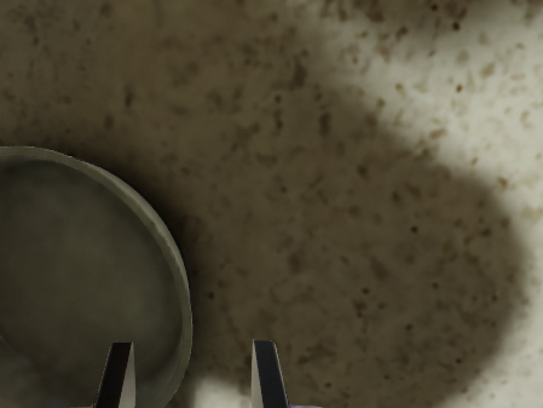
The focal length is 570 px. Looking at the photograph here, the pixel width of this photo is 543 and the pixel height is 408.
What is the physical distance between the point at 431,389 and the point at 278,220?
9.0cm

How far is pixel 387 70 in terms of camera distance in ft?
0.661

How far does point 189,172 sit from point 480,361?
0.133 metres

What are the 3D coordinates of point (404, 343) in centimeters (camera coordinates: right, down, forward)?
(5.1, 5.4, 23.1)

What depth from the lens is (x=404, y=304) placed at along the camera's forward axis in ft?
0.741

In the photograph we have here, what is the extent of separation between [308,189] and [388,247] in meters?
0.037

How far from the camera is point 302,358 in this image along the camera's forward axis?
24.3 centimetres

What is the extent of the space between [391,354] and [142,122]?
0.446 ft

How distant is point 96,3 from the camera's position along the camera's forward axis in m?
0.216

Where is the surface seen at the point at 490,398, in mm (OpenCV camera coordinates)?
(83, 75, 230)

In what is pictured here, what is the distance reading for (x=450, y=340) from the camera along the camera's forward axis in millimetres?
226

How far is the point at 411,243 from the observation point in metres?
0.218

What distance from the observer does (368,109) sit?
0.678 ft

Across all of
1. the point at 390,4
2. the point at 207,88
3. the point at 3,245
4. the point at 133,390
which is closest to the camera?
the point at 133,390

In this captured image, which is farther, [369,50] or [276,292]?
[276,292]

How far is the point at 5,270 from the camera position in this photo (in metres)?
0.260

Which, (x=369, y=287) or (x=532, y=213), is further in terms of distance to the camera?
(x=369, y=287)
